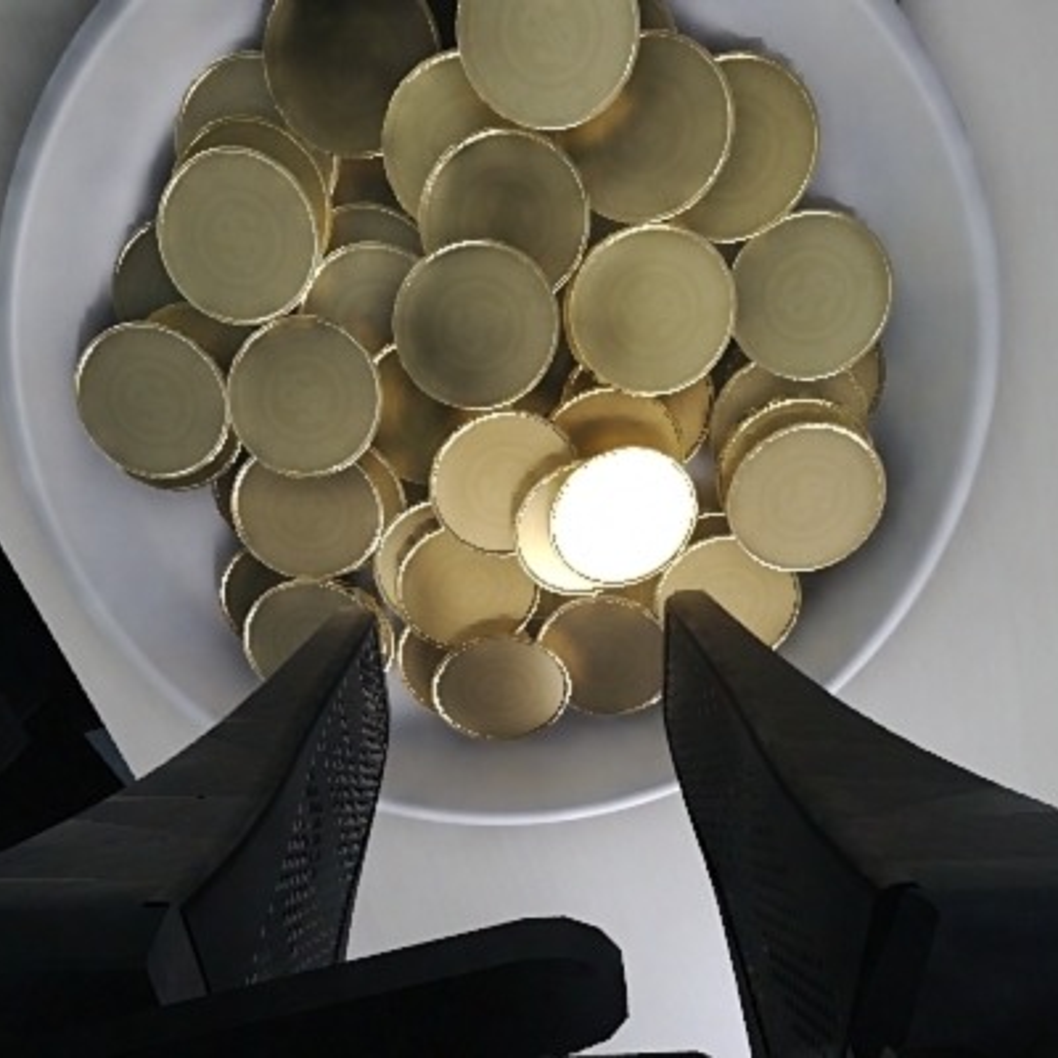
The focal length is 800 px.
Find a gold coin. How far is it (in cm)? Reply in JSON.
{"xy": [826, 477], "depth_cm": 16.9}
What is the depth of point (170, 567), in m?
0.19
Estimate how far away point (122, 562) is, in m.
0.18
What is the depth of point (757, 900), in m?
0.08
